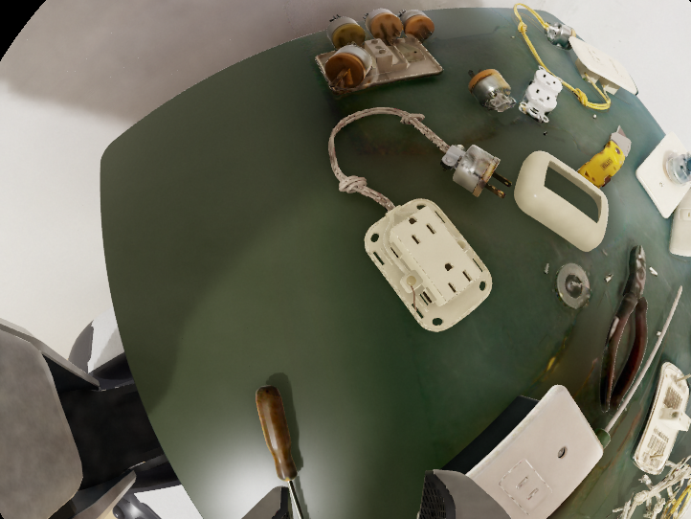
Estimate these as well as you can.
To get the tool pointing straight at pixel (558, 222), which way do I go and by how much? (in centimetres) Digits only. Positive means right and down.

(15.9, -12.1)

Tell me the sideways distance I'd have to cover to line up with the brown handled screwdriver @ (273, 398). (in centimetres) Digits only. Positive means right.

-5.6

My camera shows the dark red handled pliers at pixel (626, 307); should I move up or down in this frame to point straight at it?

up

